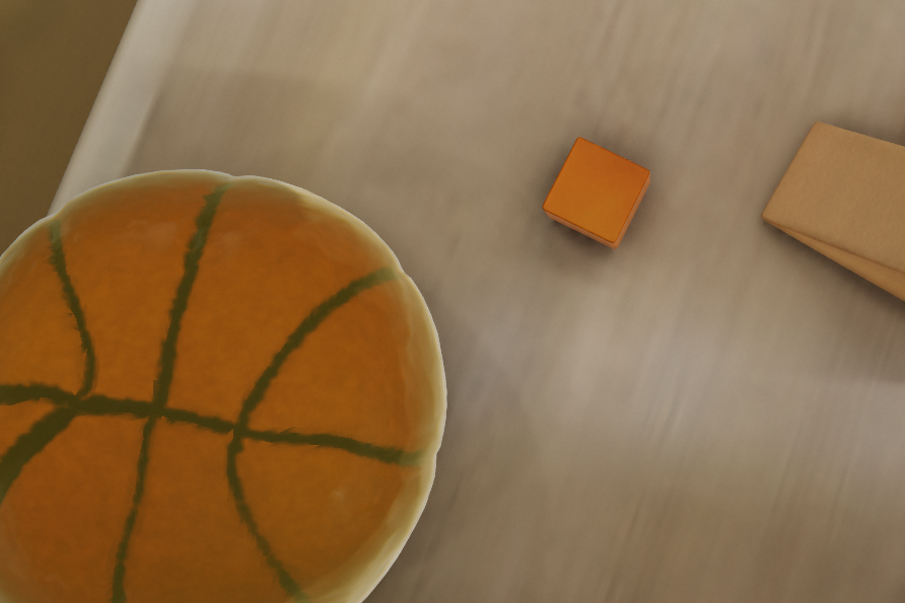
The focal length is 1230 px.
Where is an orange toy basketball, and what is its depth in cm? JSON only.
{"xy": [94, 484], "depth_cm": 28.4}
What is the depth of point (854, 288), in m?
0.394
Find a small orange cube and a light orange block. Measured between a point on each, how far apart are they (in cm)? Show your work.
Small orange cube: at (604, 198), depth ≈ 37.7 cm
Light orange block: at (884, 231), depth ≈ 36.1 cm
Difference across the image ≈ 8.3 cm
Depth difference = 37.7 - 36.1 = 1.6 cm
Straight-line distance = √(difference across the image² + depth difference²) = √(8.3² + 1.6²) = 8.5 cm
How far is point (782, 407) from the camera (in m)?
0.389
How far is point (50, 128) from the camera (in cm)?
74.8
